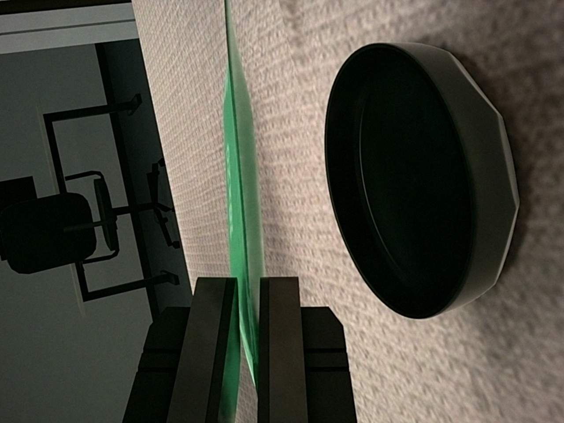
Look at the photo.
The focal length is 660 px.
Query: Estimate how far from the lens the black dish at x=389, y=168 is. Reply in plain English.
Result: Looks like 0.216m.
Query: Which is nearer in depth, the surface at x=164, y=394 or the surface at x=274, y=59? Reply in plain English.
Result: The surface at x=164, y=394 is the nearer one.
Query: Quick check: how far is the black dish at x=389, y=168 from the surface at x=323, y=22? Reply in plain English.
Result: ~0.075m
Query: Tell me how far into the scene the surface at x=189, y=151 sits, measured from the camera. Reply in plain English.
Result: The depth is 0.524m.
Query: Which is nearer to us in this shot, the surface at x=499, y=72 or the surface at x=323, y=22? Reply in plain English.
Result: The surface at x=499, y=72 is nearer the lens.
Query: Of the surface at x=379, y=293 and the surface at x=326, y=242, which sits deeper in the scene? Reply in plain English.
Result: The surface at x=326, y=242 is further away.
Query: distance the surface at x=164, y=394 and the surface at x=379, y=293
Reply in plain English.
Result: It's about 0.130m.
